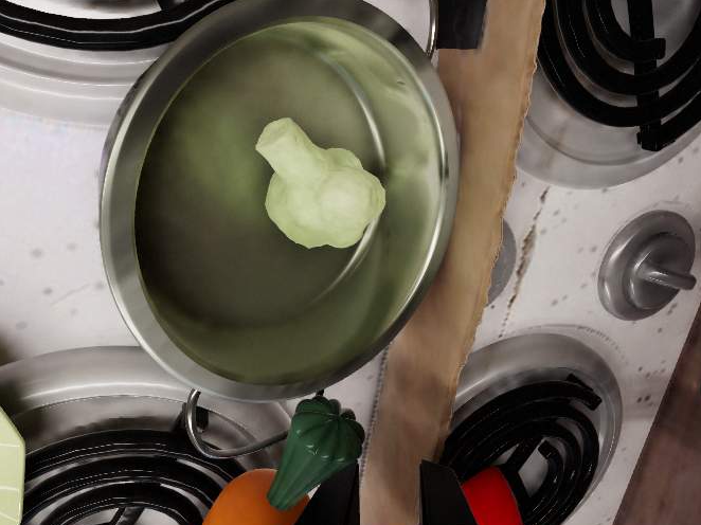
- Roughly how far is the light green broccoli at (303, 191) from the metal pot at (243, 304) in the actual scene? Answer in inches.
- 1.7 in.
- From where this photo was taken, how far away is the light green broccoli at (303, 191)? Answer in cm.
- 12.0 cm.
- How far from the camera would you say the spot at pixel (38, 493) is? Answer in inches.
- 5.8 in.
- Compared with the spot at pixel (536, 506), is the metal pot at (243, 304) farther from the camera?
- No.
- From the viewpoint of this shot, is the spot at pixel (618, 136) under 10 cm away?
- No.
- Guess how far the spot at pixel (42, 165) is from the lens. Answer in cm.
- 13.8 cm.
